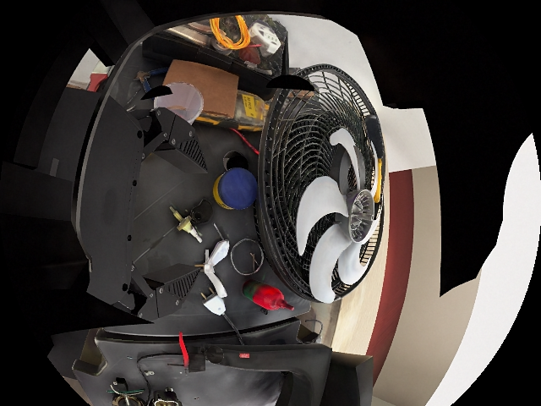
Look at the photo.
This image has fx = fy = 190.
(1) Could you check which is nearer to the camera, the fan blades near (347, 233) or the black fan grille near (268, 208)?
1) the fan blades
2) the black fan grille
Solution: 2)
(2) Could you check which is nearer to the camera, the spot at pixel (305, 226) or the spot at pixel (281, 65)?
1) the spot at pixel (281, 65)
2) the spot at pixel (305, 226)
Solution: 2)
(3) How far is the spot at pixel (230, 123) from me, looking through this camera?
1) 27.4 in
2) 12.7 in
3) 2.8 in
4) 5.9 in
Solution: 2)
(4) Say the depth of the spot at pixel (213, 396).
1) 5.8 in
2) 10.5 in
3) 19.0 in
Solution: 2)
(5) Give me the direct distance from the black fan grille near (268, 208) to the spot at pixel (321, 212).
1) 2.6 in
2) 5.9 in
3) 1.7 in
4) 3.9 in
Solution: 4)
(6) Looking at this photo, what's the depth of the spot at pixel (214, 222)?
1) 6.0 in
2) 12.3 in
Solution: 2)
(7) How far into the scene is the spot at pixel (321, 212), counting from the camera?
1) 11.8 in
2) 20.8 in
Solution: 1)
